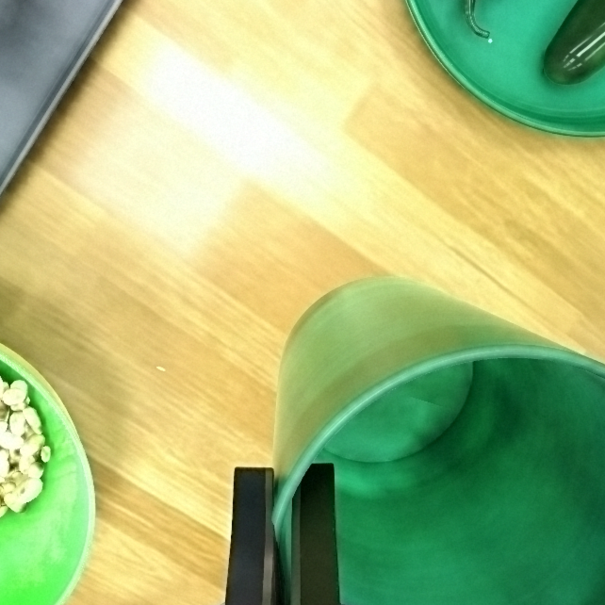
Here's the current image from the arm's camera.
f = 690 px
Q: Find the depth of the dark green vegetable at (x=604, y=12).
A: 0.292 m
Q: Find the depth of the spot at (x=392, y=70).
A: 0.312 m
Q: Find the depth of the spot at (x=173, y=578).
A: 0.369 m
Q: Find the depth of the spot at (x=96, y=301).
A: 0.326 m
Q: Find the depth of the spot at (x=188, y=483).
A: 0.356 m
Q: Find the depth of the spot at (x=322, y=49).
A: 0.307 m
